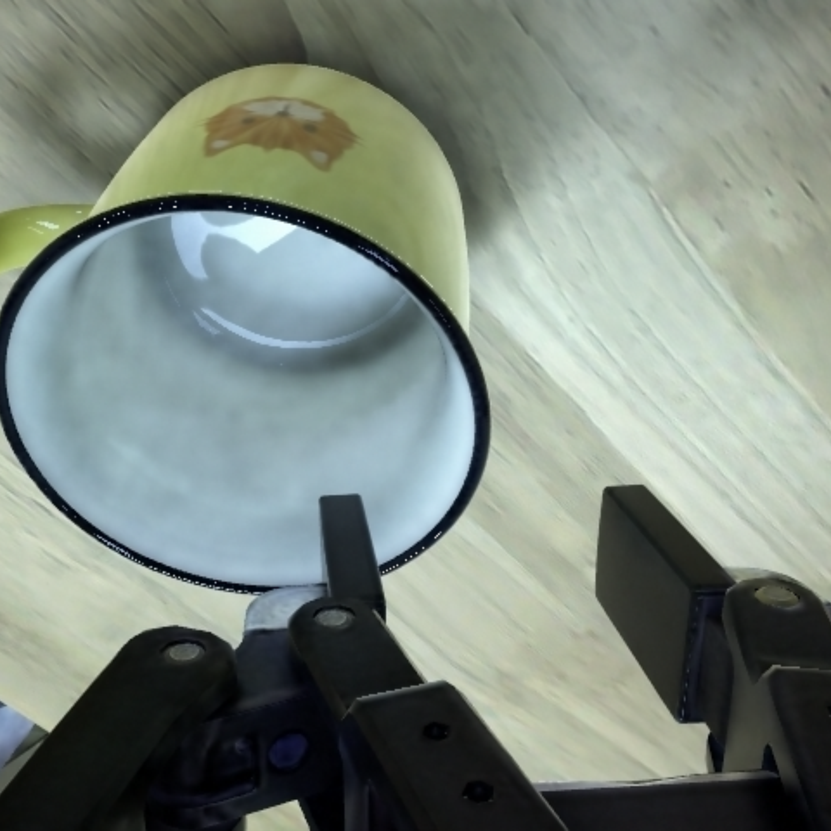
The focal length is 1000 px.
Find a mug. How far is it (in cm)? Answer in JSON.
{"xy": [314, 236], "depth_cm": 24.8}
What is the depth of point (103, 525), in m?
0.22
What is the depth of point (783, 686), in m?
0.10
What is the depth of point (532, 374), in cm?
27.9
